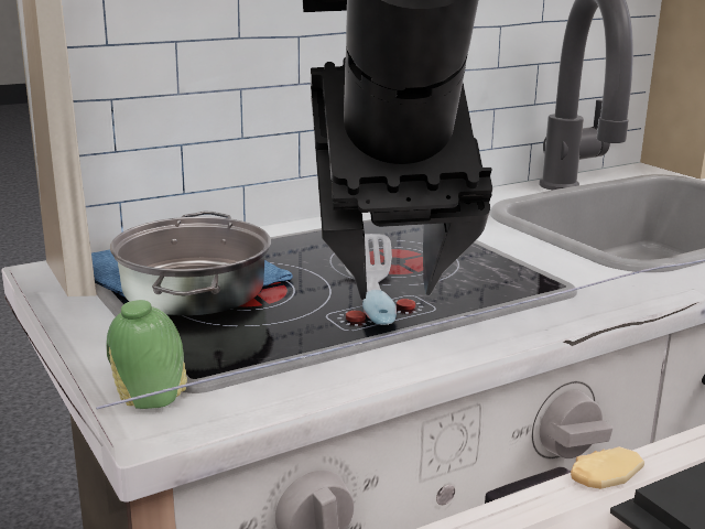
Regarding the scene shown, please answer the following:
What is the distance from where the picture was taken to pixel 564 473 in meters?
0.390

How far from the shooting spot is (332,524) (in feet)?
1.476

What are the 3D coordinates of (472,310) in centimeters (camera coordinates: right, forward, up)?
(7.4, 55.0, -2.8)

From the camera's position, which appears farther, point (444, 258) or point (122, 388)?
point (444, 258)

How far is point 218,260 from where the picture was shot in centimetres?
60.4

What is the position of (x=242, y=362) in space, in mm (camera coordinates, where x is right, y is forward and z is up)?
(-60, 480, -53)

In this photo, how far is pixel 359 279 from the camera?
1.620 feet

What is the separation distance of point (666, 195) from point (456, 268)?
33.7cm

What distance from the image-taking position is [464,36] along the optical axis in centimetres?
38.0

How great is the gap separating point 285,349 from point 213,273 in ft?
0.210

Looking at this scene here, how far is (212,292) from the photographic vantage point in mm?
519

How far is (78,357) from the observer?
1.613ft

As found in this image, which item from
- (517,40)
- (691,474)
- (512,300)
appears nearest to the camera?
(691,474)

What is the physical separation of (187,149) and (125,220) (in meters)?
0.071

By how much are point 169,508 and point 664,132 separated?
26.21 inches

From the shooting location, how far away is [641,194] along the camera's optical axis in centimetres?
84.7

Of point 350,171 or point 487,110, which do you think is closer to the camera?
point 350,171

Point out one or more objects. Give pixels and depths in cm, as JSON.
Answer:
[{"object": "spatula", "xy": [384, 305], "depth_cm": 52.5}, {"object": "metal pot", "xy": [165, 258], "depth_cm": 59.6}, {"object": "oven knob", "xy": [571, 422], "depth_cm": 54.1}]
